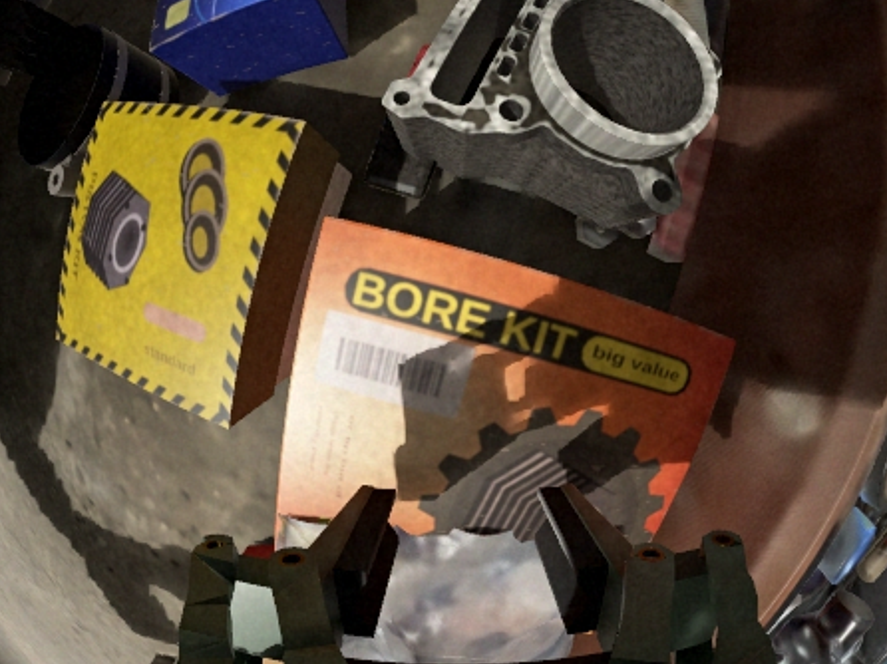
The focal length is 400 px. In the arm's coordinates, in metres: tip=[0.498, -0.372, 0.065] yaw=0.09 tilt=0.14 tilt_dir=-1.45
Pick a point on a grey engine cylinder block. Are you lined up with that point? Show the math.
Grey engine cylinder block: pixel (605, 30)
Where the gripper would land: (466, 491)
Gap right in the picture ~ 0.061 m
Gap up in the picture ~ 0.191 m
Picture right, in the arm's axes = (cos(yaw), sin(yaw)) = (cos(0.09), sin(0.09)) = (0.996, 0.090)
Picture up, in the arm's axes = (-sin(yaw), cos(yaw)) = (-0.090, 0.996)
Move = gap right * picture right + gap up * picture up = 0.061 * (0.996, 0.090) + 0.191 * (-0.090, 0.996) = (0.044, 0.196) m
Goal = tip + move = (0.498, -0.372) + (0.044, 0.196) = (0.542, -0.176) m
Distance to move = sqrt(0.044**2 + 0.196**2) = 0.201 m
Lined up (within 0.02 m)? 0.201 >= 0.02, so no
